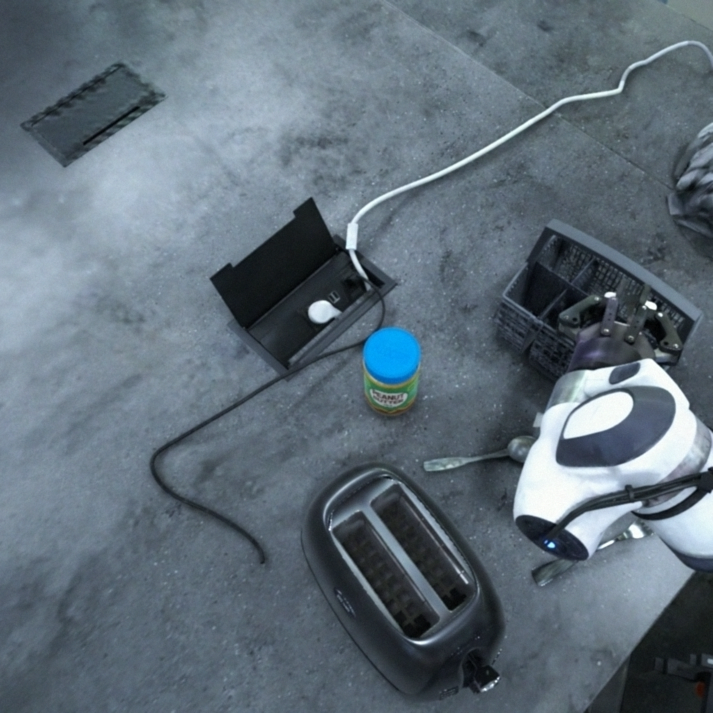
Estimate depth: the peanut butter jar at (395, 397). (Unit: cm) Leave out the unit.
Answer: 98.4
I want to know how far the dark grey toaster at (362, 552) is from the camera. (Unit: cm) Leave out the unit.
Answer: 84.6
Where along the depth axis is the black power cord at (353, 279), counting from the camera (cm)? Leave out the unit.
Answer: 115.0
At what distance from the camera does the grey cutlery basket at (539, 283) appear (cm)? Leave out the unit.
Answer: 104.1
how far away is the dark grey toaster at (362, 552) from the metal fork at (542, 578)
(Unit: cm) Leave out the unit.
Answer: 25.0
